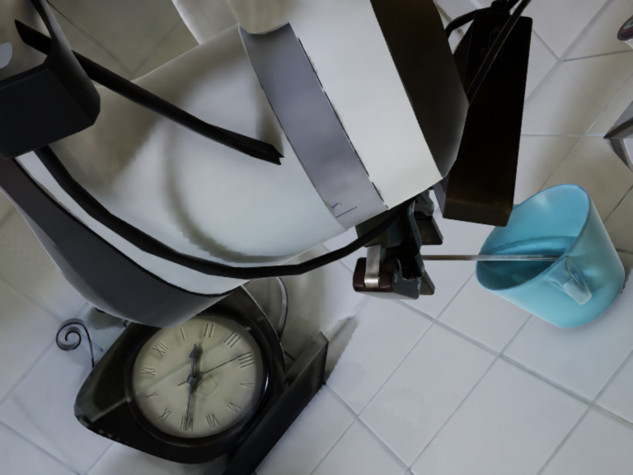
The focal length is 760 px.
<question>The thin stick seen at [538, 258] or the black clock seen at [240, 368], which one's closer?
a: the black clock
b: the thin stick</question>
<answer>b</answer>
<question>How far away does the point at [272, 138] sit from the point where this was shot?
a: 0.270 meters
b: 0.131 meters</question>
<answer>a</answer>
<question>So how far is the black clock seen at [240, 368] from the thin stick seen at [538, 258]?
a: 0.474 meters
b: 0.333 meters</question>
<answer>b</answer>
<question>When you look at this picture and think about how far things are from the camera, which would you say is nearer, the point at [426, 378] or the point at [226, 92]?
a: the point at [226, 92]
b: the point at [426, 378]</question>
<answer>a</answer>
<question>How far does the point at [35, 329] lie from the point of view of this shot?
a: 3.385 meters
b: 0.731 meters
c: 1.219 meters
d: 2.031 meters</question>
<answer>b</answer>
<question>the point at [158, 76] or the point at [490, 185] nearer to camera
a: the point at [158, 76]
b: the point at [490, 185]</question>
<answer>a</answer>
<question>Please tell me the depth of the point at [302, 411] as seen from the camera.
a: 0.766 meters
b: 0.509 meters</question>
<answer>a</answer>
